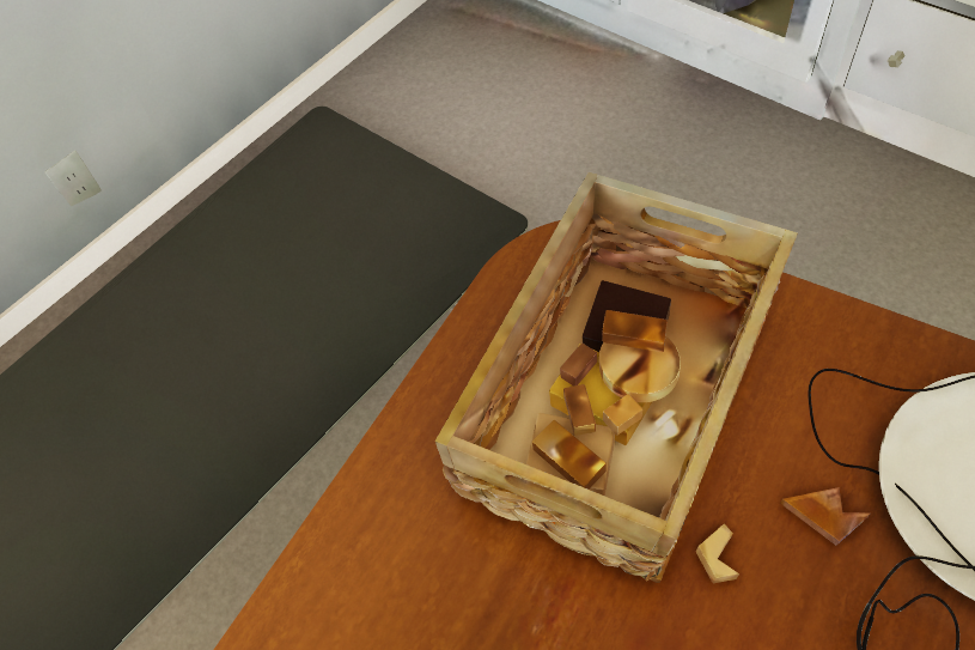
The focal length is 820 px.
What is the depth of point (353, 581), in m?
0.71
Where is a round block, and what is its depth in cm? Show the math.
Position in the image: (656, 378)
Edge pixels: (600, 374), (680, 367)
Apparent span = √((680 − 600)² + (374 − 367)²) = 80 px
Real span ≈ 7.1 cm
Distance from the camera = focal length × real span ÷ apparent span = 820 × 7.1 ÷ 80 = 72.8 cm
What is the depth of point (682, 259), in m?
0.79
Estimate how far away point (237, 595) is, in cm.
150.3
